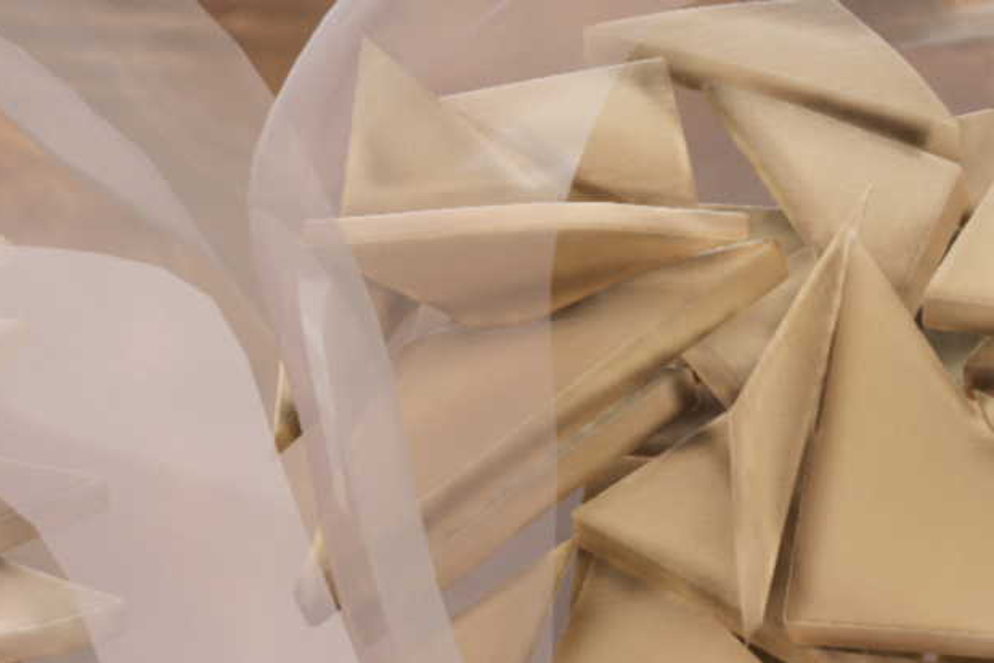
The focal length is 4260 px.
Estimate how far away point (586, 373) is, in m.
0.516
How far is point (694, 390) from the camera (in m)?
0.526
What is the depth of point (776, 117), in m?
0.548
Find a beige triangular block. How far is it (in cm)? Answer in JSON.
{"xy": [877, 469], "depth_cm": 49.8}
